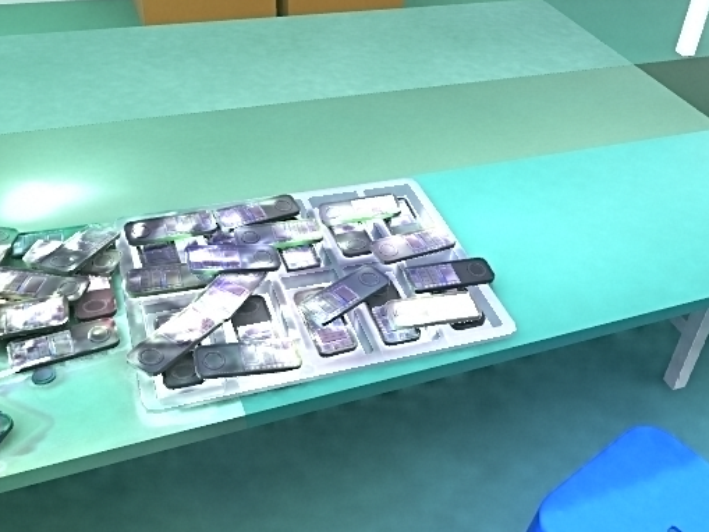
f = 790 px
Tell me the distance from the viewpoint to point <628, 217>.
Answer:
1.16m
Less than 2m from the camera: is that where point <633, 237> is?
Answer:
yes
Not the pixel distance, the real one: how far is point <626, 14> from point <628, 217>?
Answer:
0.88m
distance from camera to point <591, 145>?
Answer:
1.32m
